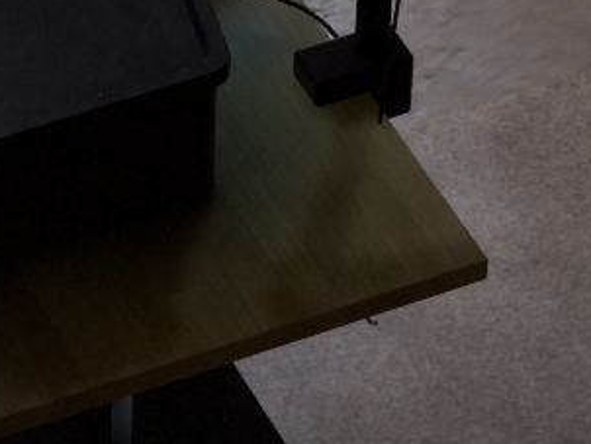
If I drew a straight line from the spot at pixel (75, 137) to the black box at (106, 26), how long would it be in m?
0.12 m
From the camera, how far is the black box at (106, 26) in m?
4.51 m
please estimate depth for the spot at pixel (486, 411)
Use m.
5.39 m
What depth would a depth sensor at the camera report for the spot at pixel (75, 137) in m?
4.45 m
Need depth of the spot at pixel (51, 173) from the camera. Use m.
4.48 m
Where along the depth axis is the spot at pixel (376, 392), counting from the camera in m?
5.40 m
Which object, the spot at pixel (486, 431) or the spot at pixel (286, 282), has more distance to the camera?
the spot at pixel (486, 431)
